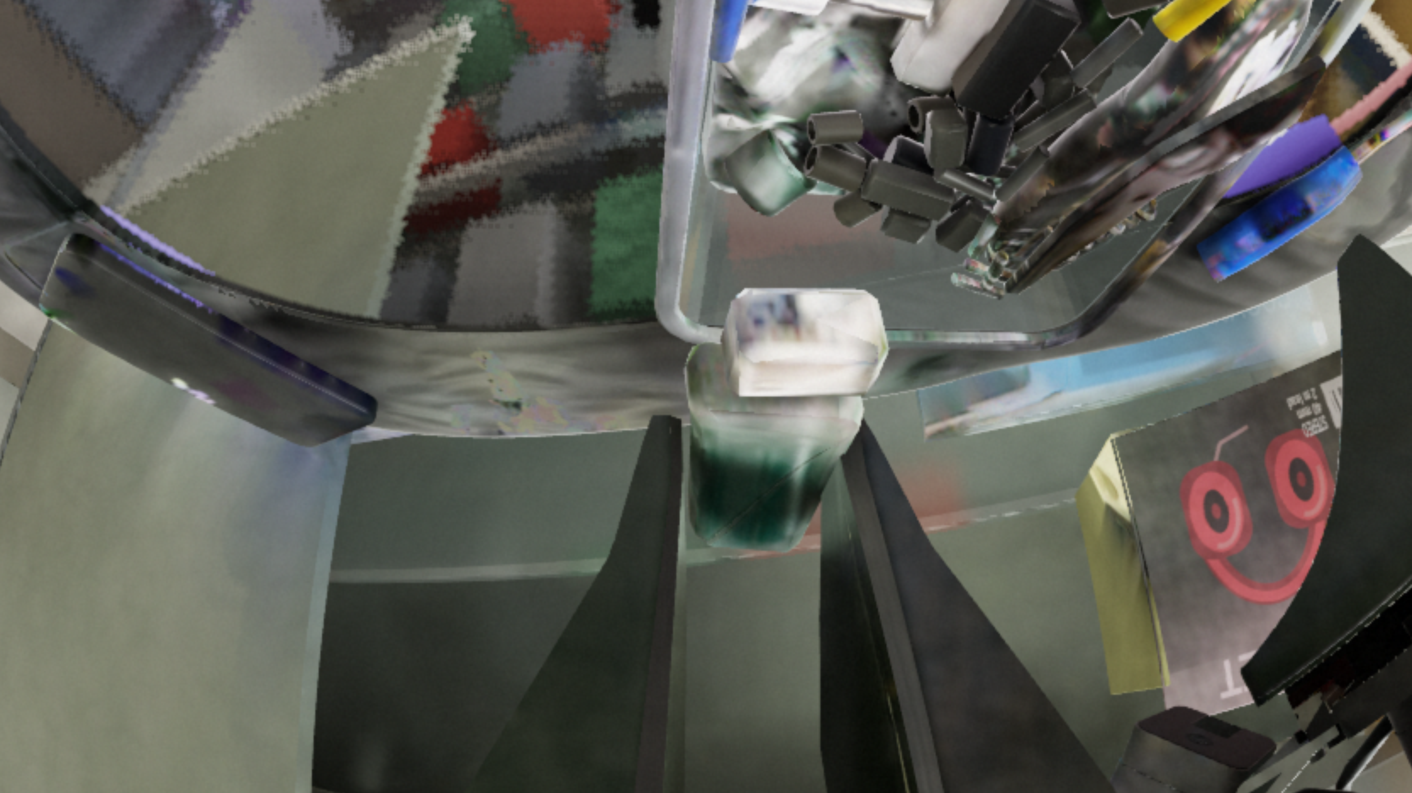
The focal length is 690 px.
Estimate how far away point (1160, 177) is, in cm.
10.1
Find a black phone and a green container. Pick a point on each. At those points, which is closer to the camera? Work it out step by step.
Black phone: pixel (83, 265), depth ≈ 17.4 cm
Green container: pixel (751, 414), depth ≈ 8.5 cm
Comparison: 8.5 < 17.4
Closer: green container
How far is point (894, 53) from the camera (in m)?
0.130
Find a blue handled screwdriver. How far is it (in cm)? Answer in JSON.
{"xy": [1268, 222], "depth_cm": 17.2}
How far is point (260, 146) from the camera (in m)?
0.158
